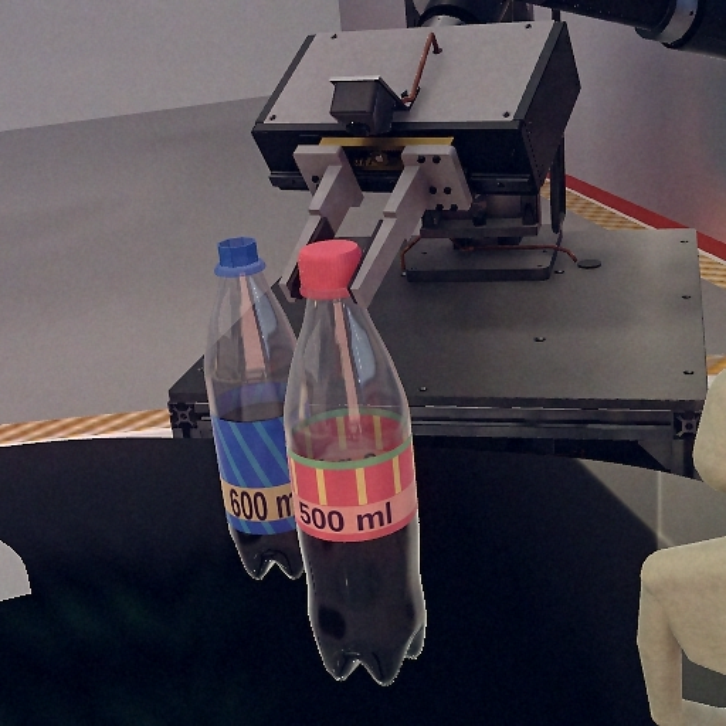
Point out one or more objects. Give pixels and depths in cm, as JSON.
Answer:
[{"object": "bottle", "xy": [373, 502], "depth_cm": 54.9}]

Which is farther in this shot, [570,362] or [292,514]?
[570,362]

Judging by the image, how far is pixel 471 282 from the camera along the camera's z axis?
1316mm

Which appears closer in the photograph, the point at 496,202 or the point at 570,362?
the point at 570,362

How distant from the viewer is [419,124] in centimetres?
55.6

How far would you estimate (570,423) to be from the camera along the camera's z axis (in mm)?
1008

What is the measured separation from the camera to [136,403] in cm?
207.5

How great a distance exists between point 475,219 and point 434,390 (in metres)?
0.372

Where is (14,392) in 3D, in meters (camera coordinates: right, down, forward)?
(-0.675, 0.056, 2.186)

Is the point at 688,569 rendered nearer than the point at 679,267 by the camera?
Yes

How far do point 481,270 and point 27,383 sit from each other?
48.06 inches

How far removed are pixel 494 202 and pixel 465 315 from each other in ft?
0.671

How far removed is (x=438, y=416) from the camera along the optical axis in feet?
3.371

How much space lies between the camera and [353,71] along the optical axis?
0.604 m

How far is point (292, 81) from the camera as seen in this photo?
617 mm

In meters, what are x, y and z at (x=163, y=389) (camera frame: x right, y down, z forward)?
(-0.376, 0.049, 2.127)

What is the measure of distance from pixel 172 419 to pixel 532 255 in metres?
0.491

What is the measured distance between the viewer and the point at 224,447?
0.717 metres
